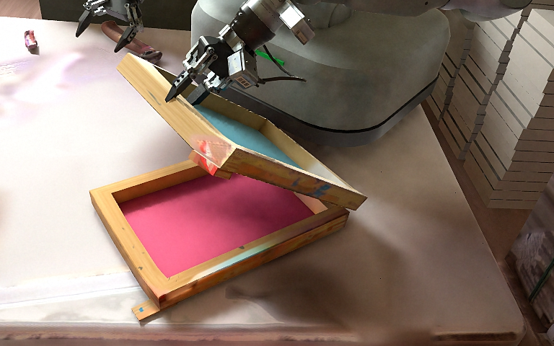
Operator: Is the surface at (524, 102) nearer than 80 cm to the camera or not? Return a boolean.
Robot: false
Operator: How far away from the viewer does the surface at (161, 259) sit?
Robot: around 96.2 cm
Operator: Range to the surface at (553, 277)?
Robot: around 101.2 cm
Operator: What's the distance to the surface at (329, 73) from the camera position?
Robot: around 112.5 cm
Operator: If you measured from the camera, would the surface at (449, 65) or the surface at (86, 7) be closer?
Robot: the surface at (86, 7)
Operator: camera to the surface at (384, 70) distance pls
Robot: around 114.9 cm
